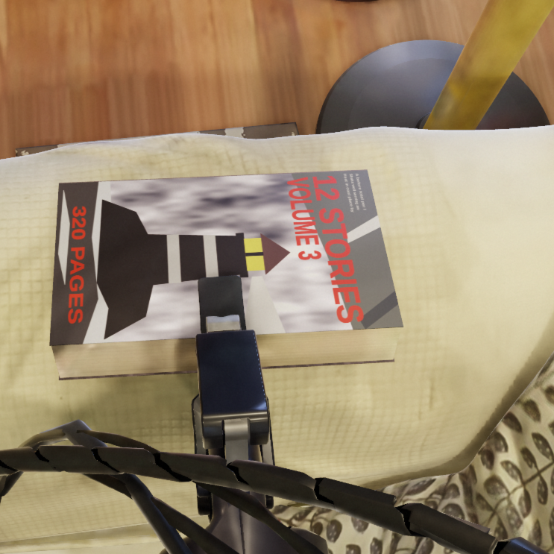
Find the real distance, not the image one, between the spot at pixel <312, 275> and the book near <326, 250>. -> around 1.8 centimetres
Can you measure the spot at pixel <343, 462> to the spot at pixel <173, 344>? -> around 22.7 centimetres
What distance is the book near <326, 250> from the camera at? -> around 44.3 centimetres
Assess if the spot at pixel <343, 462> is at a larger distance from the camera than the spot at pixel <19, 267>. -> yes
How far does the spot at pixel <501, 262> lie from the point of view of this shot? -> around 54.0 centimetres
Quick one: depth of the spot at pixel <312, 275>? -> around 43.4 centimetres
